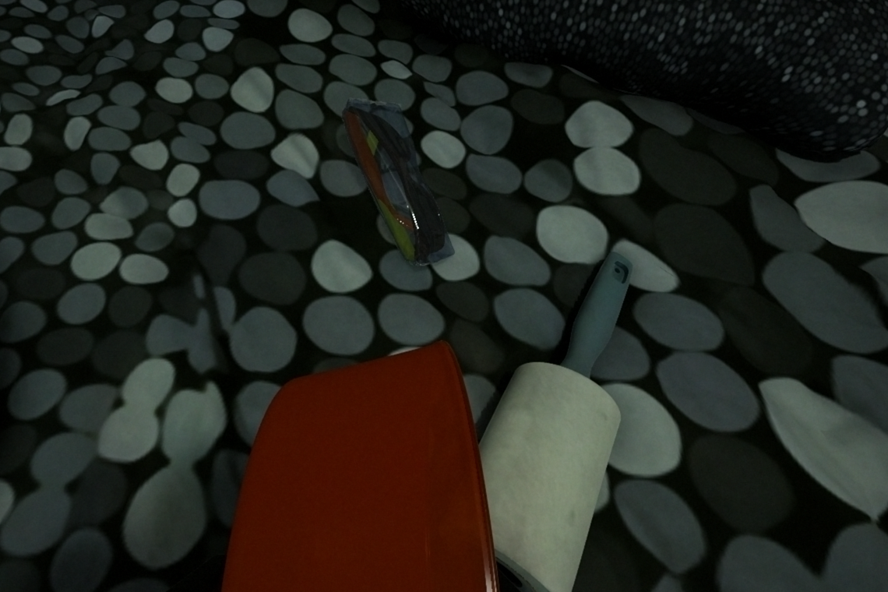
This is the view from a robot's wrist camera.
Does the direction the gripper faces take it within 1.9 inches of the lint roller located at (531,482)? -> no
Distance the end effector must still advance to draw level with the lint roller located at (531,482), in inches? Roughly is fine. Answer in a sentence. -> The lint roller located at (531,482) is 4 inches ahead.
